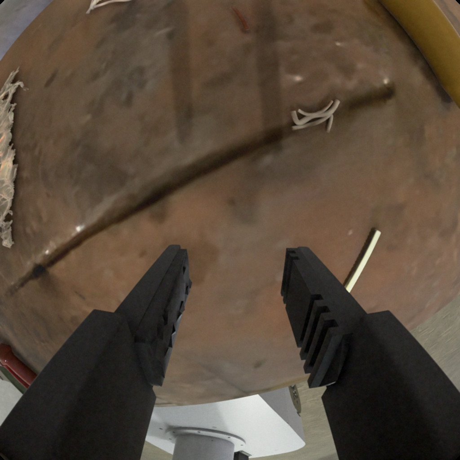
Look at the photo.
Right now, the point at (216, 320) is 5.7 cm from the gripper tips.
Your fingertips get to the point at (362, 170) if you move the hand 5.7 cm right, 3.1 cm up and 3.0 cm forward.
Measured in the wrist cam image, the point at (366, 188)'s vertical distance from the end effector's aim line is 2.3 cm up.
To grasp the point at (366, 188), the jaws have to slide right.
The approach-axis offset between the TCP and the point at (366, 188) is 3.0 cm.
